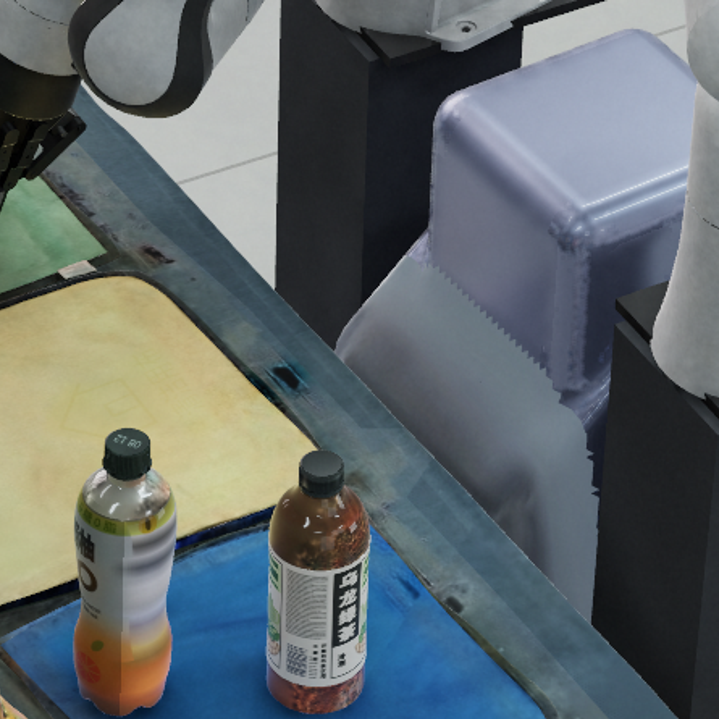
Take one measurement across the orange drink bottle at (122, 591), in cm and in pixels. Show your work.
True size: about 5.5 cm
Opposite edges: (81, 591), (166, 592)
Size in the image = sqrt((166 - 81)^2 + (592 - 591)^2) = 85 px
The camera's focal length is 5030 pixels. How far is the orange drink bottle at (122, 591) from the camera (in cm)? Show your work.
Depth = focal length * true size / size in the image = 5030 * 5.5 / 85 = 325.5 cm
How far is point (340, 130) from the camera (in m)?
3.968
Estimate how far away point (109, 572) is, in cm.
323.2
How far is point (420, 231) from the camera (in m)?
4.028
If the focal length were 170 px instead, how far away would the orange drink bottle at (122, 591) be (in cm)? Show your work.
Depth = focal length * true size / size in the image = 170 * 5.5 / 85 = 11.0 cm
